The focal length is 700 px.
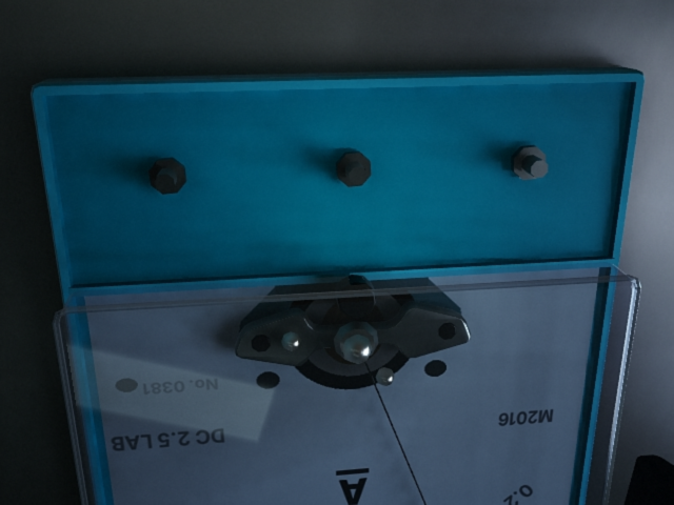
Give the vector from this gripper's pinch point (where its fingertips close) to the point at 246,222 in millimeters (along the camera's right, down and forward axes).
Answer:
(-11, -42, 4)

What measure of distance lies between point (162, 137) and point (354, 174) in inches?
1.17

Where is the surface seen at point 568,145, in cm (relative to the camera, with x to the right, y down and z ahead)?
(3.8, -1.8, 11.6)

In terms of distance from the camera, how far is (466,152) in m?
0.11

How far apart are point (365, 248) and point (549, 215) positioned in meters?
0.03

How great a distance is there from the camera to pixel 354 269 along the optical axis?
11.9cm

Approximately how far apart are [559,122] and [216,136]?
0.181 feet

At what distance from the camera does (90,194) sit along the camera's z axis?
109 mm

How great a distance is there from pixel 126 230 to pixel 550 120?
0.07 metres

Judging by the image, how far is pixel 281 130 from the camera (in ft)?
0.36

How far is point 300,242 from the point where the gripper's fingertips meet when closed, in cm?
3.9

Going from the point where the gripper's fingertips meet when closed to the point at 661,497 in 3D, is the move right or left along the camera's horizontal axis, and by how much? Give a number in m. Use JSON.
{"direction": "right", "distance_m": 0.050}

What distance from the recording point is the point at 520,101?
113 millimetres

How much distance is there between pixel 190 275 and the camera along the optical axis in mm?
116

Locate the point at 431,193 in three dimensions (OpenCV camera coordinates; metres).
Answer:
(0.016, -0.010, 0.116)

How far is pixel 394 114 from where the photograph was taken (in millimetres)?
111

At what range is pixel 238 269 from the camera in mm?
116

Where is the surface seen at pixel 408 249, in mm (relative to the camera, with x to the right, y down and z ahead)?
(12, 0, 119)

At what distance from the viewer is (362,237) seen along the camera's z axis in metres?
0.12

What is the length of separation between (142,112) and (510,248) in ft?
0.21
